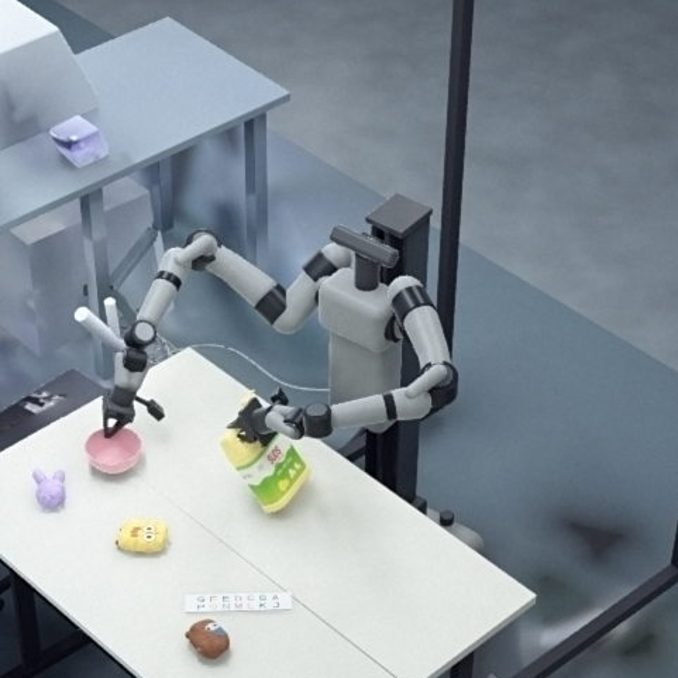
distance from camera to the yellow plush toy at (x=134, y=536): 4.38 m
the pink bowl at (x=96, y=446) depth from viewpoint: 4.64 m
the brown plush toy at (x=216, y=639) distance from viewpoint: 4.13 m
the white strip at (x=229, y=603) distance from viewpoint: 4.27 m
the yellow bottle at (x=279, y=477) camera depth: 4.46 m
